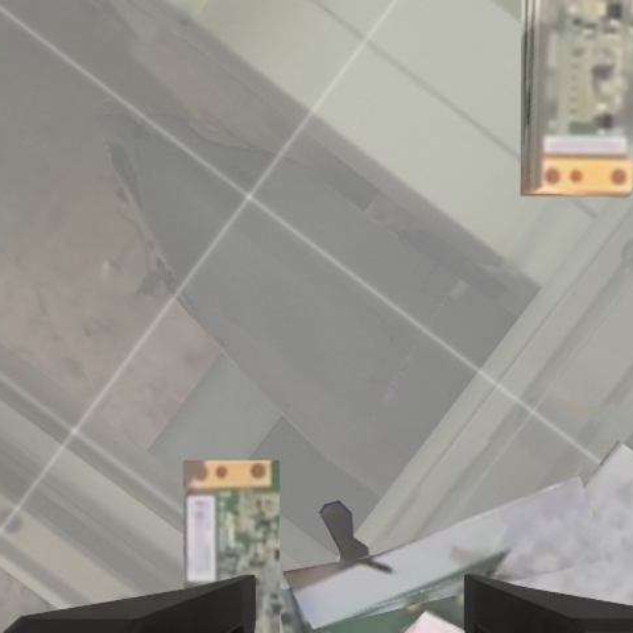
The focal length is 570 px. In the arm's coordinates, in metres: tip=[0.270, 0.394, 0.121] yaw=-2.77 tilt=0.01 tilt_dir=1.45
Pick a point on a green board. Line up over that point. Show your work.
Green board: at (529, 99)
Where the gripper would land: (362, 519)
Gap right in the image ~ 0.056 m
Gap up in the image ~ 0.146 m
Image right, in the arm's axes = (cos(yaw), sin(yaw)) = (cos(-2.77), sin(-2.77)) = (-0.932, -0.363)
Image up, in the arm's axes = (-sin(yaw), cos(yaw)) = (0.363, -0.932)
Move = gap right * image right + gap up * image up = 0.056 * (-0.932, -0.363) + 0.146 * (0.363, -0.932) = (0.001, -0.156) m
New position = tip + move = (0.270, 0.394) + (0.001, -0.156) = (0.271, 0.238) m
Length of the move = sqrt(0.001**2 + (-0.156)**2) = 0.156 m
Lined up before moving (within 0.02 m)? 0.156 >= 0.02, so no
